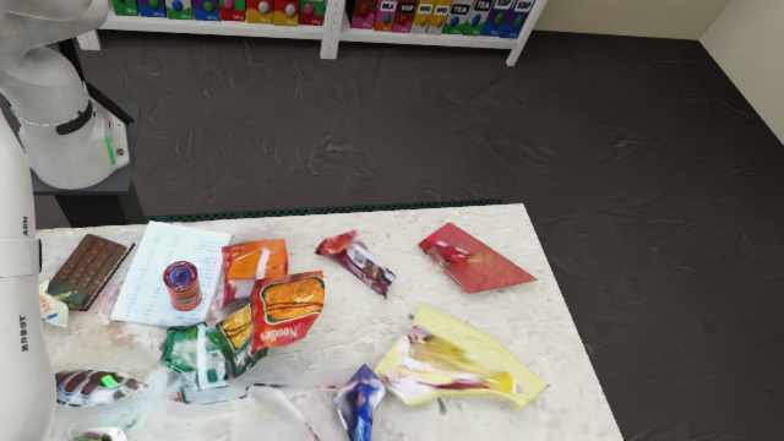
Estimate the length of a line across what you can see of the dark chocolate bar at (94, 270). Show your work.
True size ≈ 8.6 cm
Endpoints: (71, 253), (108, 281)
Apparent size = √((108 - 71)² + (281 - 253)²) = 46 px
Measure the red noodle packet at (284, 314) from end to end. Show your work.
True size ≈ 11.2 cm
Endpoints: (251, 314), (319, 314)
Apparent size = 319 - 251 = 68 px
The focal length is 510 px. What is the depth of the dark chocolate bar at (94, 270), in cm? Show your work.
Depth = focal length × true size / apparent size = 510 × 8.6 / 46 = 95.3 cm
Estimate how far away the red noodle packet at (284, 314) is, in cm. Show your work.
Depth = focal length × true size / apparent size = 510 × 11.2 / 68 = 84.0 cm
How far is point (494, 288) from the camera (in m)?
1.031
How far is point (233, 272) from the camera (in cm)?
92.6
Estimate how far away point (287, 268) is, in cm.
95.4
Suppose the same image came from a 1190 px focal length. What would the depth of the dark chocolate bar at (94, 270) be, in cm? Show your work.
Depth = focal length × true size / apparent size = 1190 × 8.6 / 46 = 222.5 cm
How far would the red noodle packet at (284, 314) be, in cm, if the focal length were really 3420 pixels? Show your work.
Depth = focal length × true size / apparent size = 3420 × 11.2 / 68 = 563.3 cm
